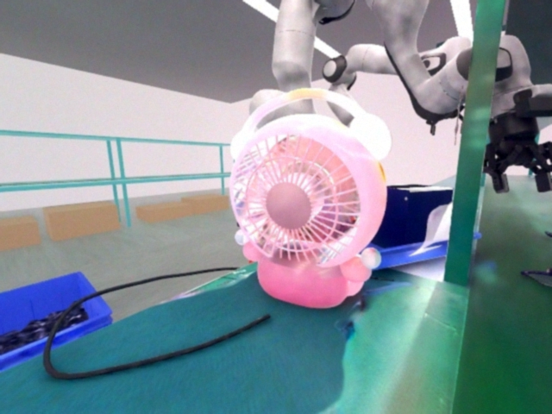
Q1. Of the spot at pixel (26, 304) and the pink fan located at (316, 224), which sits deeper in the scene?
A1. spot at pixel (26, 304)

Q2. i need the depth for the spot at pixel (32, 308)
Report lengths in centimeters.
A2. 108.0

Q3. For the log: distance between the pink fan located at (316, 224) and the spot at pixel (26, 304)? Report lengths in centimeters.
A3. 141.5

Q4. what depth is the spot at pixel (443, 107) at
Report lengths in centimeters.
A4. 56.2

